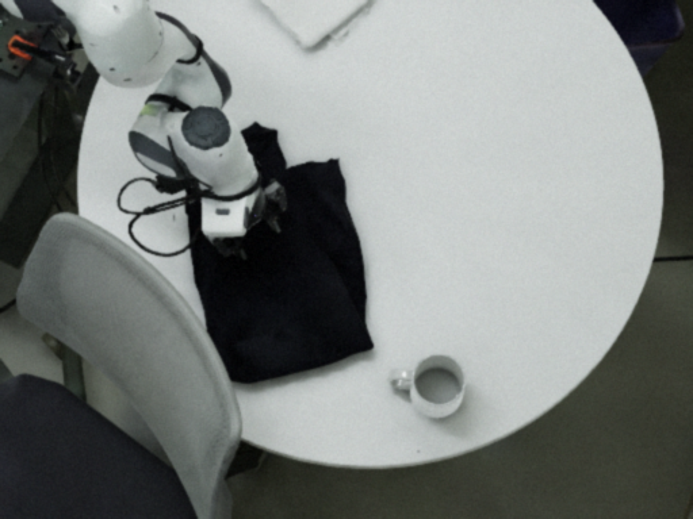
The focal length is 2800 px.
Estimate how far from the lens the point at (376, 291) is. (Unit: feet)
14.2 ft
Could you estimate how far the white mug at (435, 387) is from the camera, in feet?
14.0 ft
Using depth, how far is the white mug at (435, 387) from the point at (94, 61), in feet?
2.6 ft
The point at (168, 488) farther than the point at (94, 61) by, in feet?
2.2 ft
